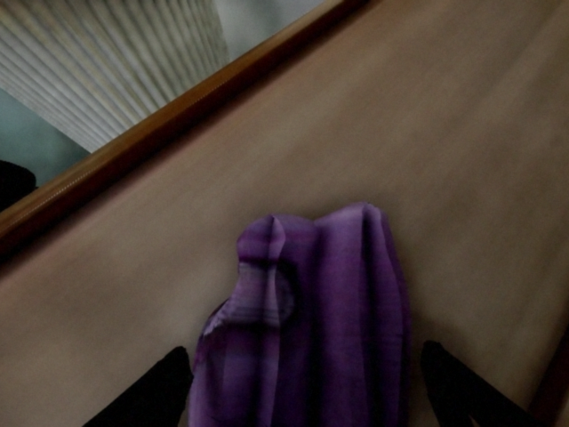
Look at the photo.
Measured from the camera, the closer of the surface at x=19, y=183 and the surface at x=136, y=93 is the surface at x=136, y=93.
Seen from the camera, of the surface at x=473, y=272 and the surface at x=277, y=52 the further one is the surface at x=277, y=52.
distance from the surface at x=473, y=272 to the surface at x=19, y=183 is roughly 0.81 m
